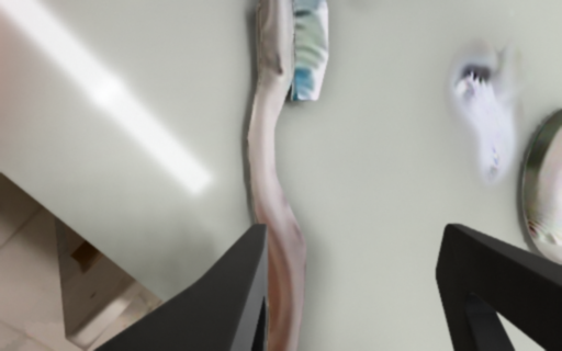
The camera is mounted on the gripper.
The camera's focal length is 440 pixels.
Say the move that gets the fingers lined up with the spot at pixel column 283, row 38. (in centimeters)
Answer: left 1.5 cm; up 3.5 cm
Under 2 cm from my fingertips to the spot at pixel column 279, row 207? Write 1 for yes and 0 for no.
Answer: 0
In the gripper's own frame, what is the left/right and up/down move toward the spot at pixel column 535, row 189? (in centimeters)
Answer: right 8.7 cm; down 3.1 cm
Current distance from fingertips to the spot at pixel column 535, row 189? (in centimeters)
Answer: 12.1 cm
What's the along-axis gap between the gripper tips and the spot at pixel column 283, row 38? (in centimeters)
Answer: 4.7 cm
